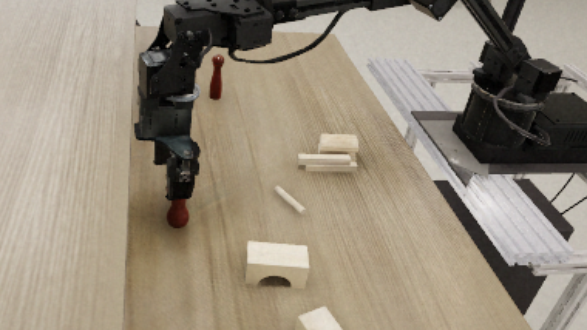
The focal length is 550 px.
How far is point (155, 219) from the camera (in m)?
0.60
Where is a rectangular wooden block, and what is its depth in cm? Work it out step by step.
Location: (286, 261)
Edges: (244, 262), (308, 267)
Size in the image = sqrt((308 - 244)^2 + (267 - 262)^2) = 64 px
Actual size: about 6.2 cm
Distance = focal length * actual size / size in the image = 550 * 6.2 / 64 = 53.3 cm
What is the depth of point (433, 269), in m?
0.58
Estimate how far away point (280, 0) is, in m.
0.50
